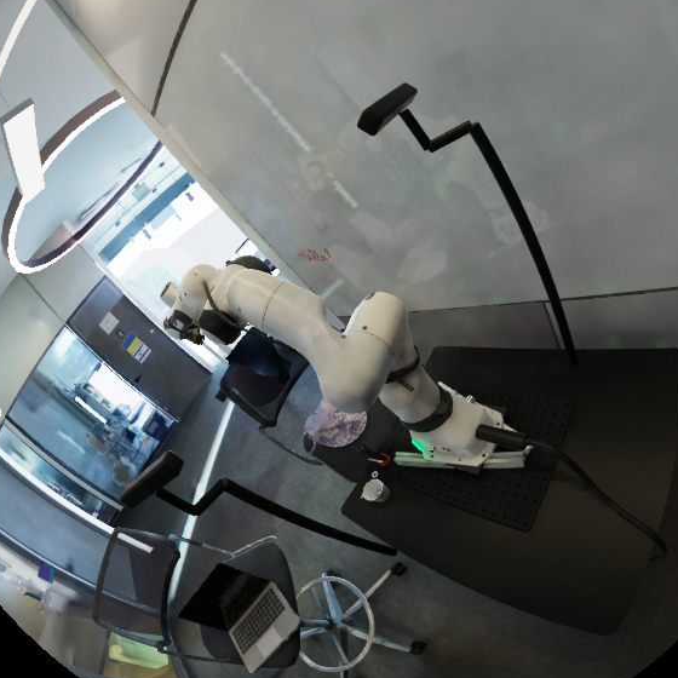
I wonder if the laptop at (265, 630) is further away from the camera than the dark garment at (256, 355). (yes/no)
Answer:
no
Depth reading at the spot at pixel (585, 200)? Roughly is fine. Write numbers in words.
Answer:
forty-seven centimetres
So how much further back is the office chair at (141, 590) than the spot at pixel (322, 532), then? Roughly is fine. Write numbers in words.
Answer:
twenty-eight centimetres
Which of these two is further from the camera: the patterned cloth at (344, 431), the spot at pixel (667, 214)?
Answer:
the patterned cloth at (344, 431)
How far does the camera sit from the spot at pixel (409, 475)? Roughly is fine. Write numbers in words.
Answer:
seventy-seven centimetres
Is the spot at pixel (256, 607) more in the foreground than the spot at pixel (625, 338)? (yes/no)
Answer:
no
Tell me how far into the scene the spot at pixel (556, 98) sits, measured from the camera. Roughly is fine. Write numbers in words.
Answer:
thirty-five centimetres
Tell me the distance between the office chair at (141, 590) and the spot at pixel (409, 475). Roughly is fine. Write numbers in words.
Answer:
one hundred thirteen centimetres
